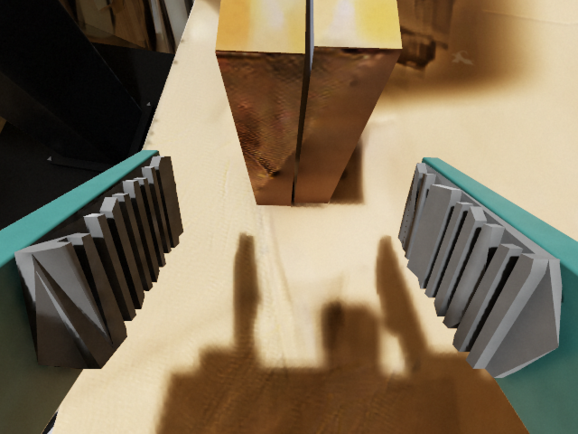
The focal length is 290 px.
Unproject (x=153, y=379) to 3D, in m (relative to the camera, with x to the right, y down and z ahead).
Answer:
(-0.064, 0.077, 0.136)

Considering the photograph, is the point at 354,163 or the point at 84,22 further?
the point at 84,22

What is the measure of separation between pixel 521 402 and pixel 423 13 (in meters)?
0.240

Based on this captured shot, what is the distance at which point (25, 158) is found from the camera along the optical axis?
59.9 centimetres

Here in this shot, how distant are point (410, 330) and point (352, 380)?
1.49 inches

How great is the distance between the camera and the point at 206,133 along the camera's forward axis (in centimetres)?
17.2

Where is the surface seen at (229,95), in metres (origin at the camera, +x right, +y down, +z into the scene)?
(-0.015, -0.031, 0.073)

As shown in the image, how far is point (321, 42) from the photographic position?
0.062 metres

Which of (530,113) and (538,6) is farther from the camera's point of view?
(538,6)

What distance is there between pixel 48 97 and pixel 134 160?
471 mm

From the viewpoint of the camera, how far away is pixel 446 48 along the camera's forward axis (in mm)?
194

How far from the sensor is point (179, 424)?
0.131 metres

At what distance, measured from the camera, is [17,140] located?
610 mm

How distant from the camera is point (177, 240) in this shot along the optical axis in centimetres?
7.9

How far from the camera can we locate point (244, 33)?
62 millimetres

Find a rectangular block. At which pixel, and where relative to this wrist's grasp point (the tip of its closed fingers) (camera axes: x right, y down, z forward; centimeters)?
[261, 86], offset (-0.7, -2.6, -0.9)

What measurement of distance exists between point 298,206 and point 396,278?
6.5 cm

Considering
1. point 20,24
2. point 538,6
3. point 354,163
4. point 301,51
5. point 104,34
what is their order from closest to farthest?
point 301,51 → point 354,163 → point 538,6 → point 20,24 → point 104,34
